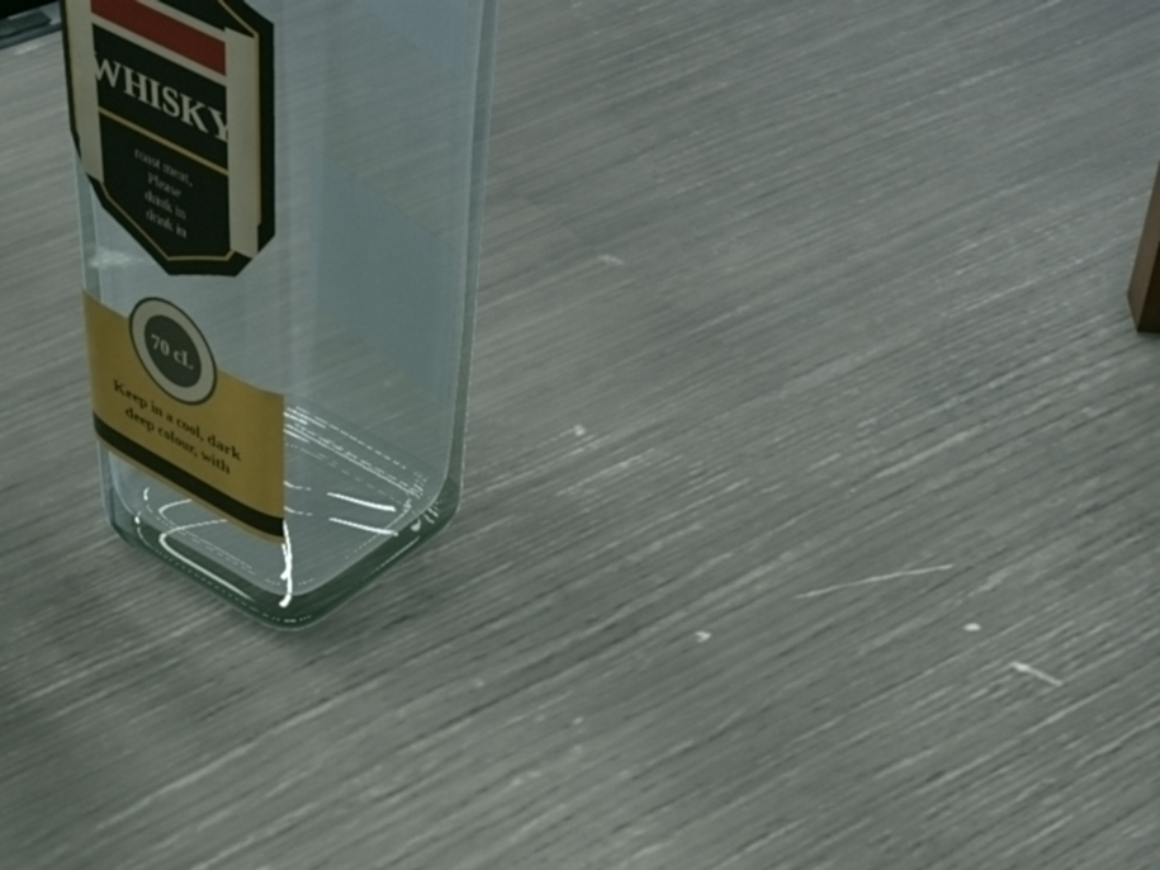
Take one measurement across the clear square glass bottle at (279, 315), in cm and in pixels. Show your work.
Physical size ≈ 7.9 cm
Edge pixels: (83, 315), (475, 315)
Size in pixels = 475 - 83 = 392 px
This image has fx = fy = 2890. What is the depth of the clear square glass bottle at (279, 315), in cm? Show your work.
Distance = focal length · physical size / size in pixels = 2890 · 7.9 / 392 = 58.2 cm
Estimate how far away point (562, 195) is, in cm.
72.9
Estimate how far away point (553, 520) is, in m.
0.628
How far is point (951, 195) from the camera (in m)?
0.731
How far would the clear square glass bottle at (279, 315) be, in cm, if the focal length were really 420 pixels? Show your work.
Distance = focal length · physical size / size in pixels = 420 · 7.9 / 392 = 8.5 cm
